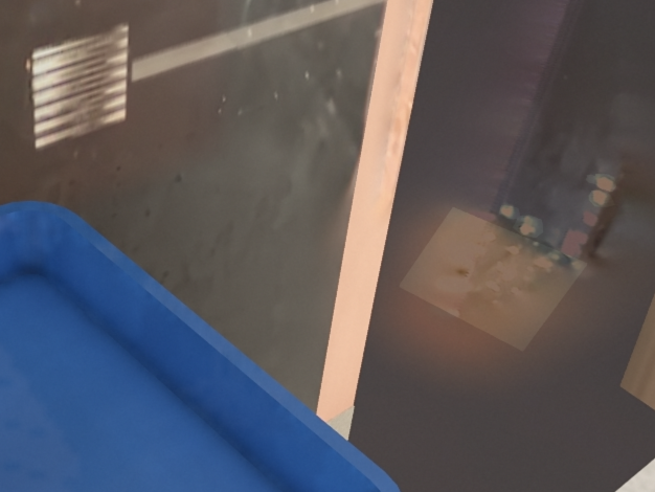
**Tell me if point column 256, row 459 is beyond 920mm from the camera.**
Nope

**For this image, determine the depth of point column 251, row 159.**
Roughly 777mm

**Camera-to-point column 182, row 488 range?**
Roughly 444mm

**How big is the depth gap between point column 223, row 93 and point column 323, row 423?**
Roughly 283mm

